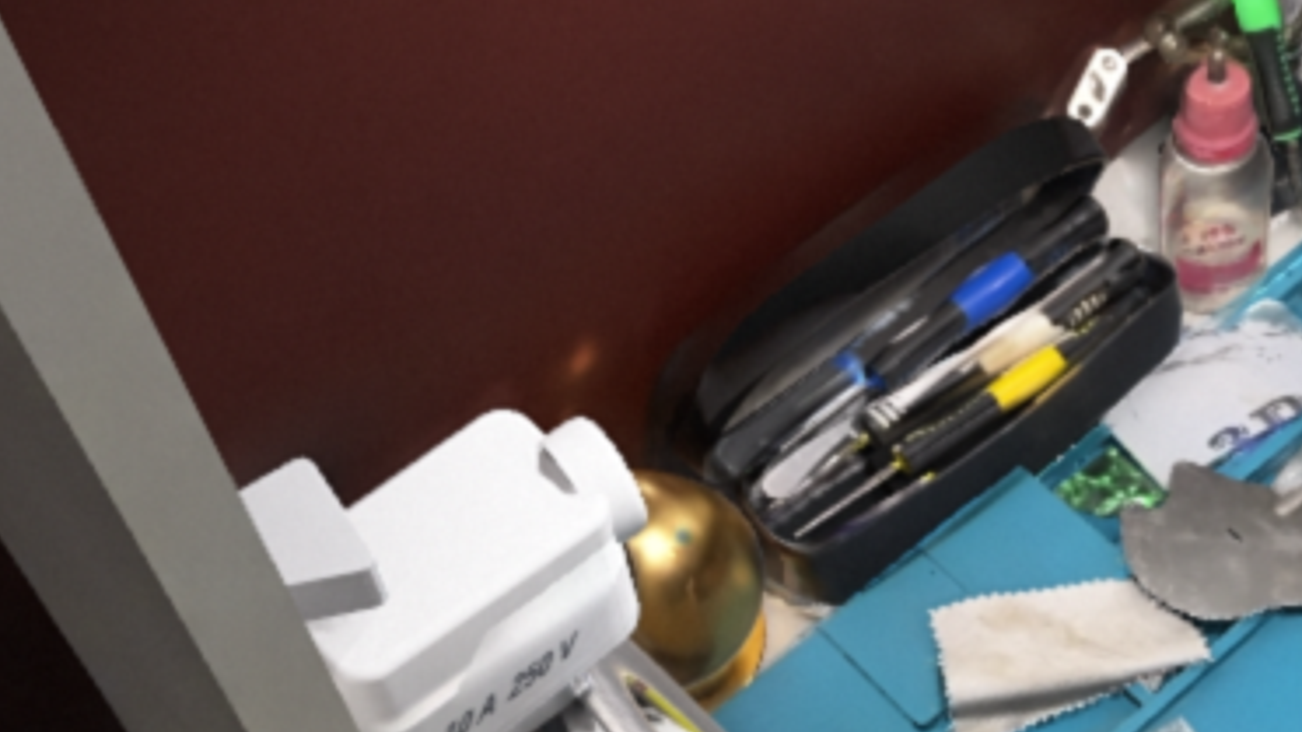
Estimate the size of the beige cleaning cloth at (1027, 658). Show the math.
Real size ≈ 7.4 cm
Edges: (945, 681), (1182, 616)
Apparent size = √((1182 − 945)² + (681 − 616)²) = 246 px
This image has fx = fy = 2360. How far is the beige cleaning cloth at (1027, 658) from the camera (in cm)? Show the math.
Distance = focal length × real size / apparent size = 2360 × 7.4 / 246 = 71.0 cm
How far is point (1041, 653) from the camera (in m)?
0.672
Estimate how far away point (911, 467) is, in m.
0.709
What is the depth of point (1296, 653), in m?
0.677
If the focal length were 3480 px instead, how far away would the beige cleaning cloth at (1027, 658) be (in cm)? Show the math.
Distance = focal length × real size / apparent size = 3480 × 7.4 / 246 = 104.7 cm
